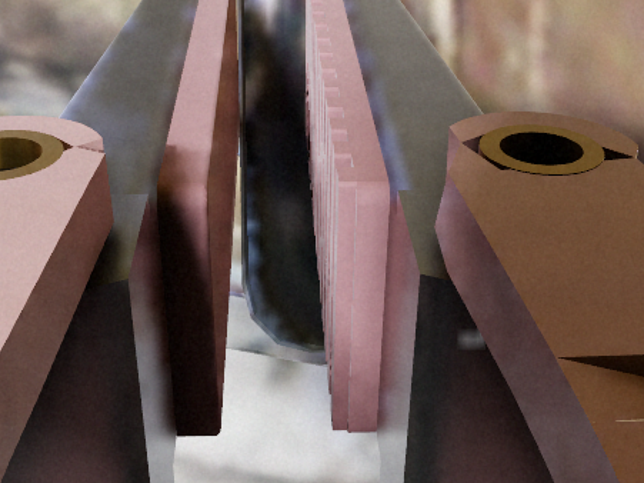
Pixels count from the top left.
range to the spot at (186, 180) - 5.6 centimeters.
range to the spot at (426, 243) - 4.7 centimeters.
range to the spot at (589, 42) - 12.0 centimeters.
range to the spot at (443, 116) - 6.3 centimeters.
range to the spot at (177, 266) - 5.7 centimeters.
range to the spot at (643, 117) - 11.9 centimeters.
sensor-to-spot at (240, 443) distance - 18.1 centimeters.
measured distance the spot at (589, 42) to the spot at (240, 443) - 10.2 centimeters.
